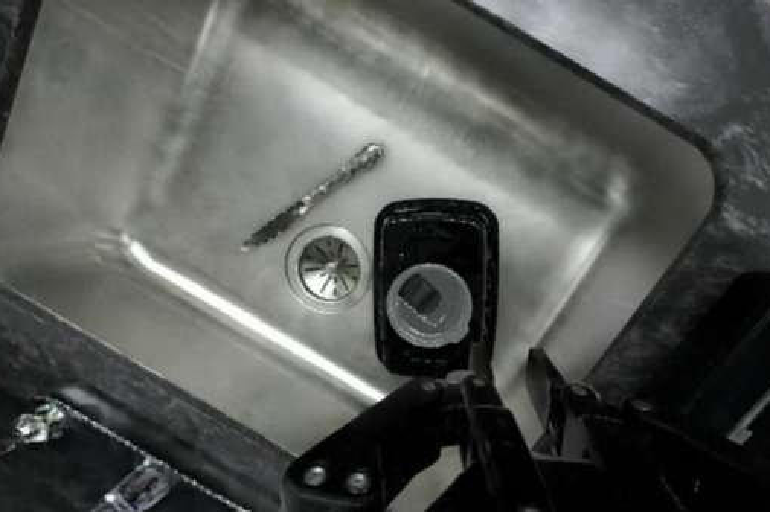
Operator: Set the gripper width for the sink drain strainer: how wide is it?
A. 3 inches B. 6 inches C. 12 inches D. 2 inches
Robot: A. 3 inches
Operator: the depth at the sink drain strainer?
A. 34 inches B. 4 inches C. 8 inches D. 17 inches
Robot: D. 17 inches
